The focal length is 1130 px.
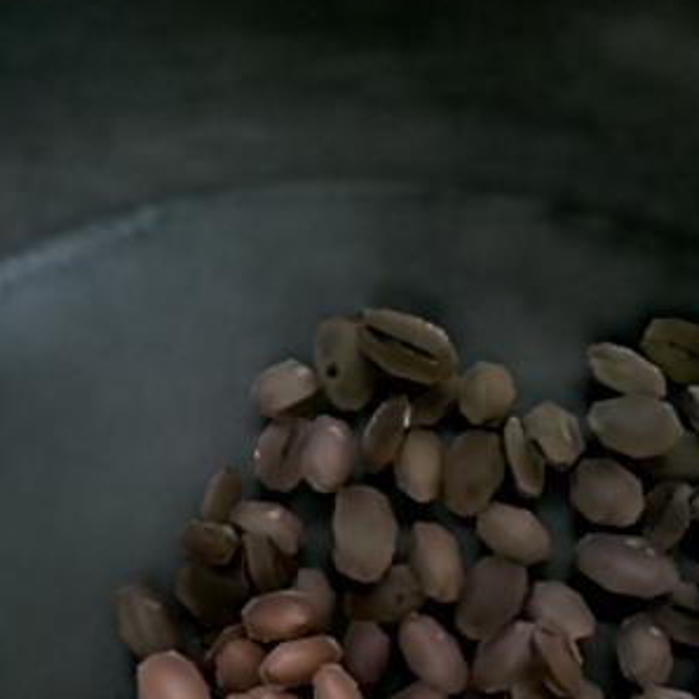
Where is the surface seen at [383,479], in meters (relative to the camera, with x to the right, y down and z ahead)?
(0.004, 0.016, 0.136)

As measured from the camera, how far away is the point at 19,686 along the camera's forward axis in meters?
0.128

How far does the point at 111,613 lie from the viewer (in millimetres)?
131

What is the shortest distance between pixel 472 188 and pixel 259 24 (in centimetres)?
3.3

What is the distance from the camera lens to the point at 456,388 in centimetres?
13.5

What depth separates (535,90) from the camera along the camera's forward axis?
14.4cm

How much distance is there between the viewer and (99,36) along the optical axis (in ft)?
0.458

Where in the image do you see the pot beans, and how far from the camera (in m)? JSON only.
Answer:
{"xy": [540, 662], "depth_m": 0.116}

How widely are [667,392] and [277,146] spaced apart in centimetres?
5.7

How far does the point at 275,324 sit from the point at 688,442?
5.1 cm

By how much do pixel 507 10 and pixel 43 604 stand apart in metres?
0.088

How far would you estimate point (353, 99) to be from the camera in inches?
5.79

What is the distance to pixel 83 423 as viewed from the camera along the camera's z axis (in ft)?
0.456

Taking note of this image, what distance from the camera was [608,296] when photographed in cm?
14.3

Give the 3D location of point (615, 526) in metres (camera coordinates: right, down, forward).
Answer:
(0.030, 0.020, 0.130)
